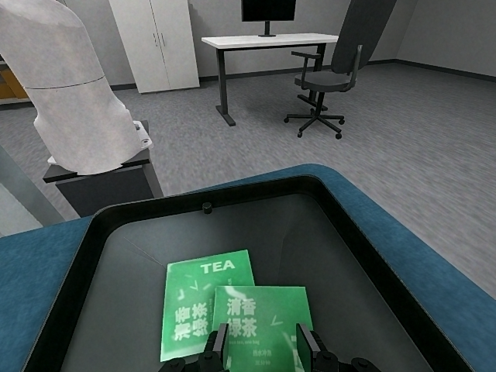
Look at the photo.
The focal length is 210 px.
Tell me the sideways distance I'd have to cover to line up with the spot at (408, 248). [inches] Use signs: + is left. -7.3
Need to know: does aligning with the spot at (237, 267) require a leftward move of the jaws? Yes
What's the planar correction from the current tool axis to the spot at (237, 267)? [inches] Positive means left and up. [0.9, 1.5]
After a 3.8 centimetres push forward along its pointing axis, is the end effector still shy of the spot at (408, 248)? Yes
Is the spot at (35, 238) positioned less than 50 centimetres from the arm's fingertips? Yes
